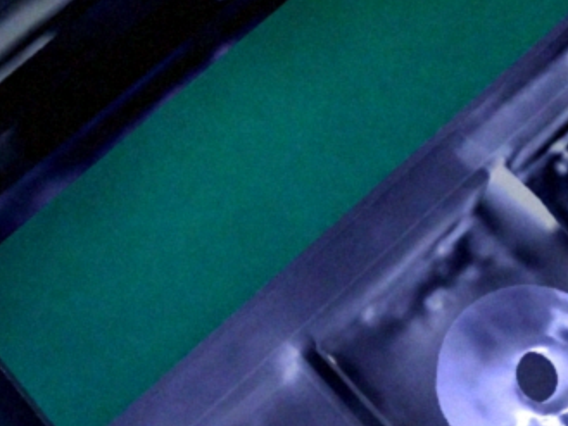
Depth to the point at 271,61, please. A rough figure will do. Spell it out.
twenty-one centimetres
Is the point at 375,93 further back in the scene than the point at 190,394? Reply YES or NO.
YES
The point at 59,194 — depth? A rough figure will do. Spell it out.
twenty-one centimetres
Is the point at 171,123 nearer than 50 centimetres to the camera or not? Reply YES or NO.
YES
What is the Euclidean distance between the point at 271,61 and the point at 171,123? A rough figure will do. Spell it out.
three centimetres
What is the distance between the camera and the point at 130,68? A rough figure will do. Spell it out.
nineteen centimetres
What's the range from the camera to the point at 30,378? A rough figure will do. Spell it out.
nineteen centimetres
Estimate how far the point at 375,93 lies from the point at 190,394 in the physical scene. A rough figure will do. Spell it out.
ten centimetres
